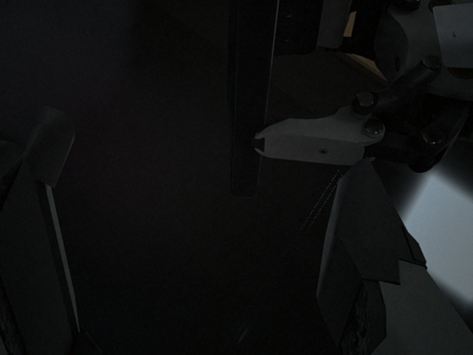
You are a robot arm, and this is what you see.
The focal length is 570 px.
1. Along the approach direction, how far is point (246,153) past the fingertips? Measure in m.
Still 0.117 metres.
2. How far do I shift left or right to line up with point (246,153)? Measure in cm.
Just about 2.3 centimetres right.
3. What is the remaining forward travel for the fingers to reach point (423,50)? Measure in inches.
About 5.5 inches along the axis.
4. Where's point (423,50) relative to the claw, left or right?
Point (423,50)? right.
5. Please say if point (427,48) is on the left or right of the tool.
From what I can see, right.
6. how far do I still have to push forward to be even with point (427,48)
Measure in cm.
14.0 centimetres or so.
